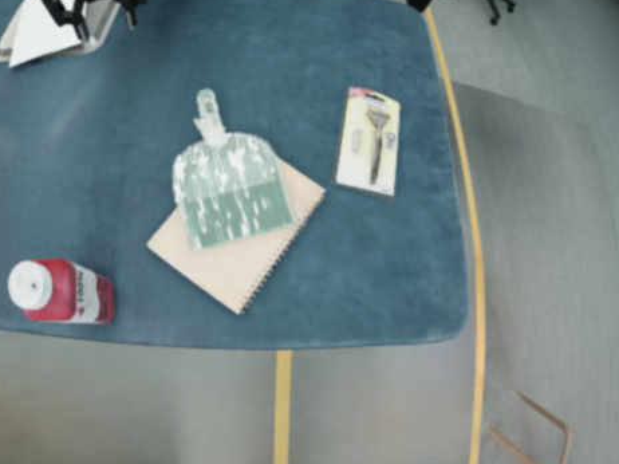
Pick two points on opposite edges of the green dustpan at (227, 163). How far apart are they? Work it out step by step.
Actual span ≈ 13.7 cm
Edges: (172, 178), (274, 151)
Apparent span = √((274 − 172)² + (178 − 151)²) = 106 px
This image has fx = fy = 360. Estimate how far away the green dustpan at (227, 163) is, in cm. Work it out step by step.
Depth = focal length × actual span / apparent span = 360 × 13.7 / 106 = 46.5 cm
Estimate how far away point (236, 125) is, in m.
0.51
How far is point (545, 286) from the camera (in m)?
1.57
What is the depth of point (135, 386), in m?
1.01
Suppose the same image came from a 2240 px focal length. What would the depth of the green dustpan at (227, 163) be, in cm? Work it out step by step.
Depth = focal length × actual span / apparent span = 2240 × 13.7 / 106 = 289.5 cm
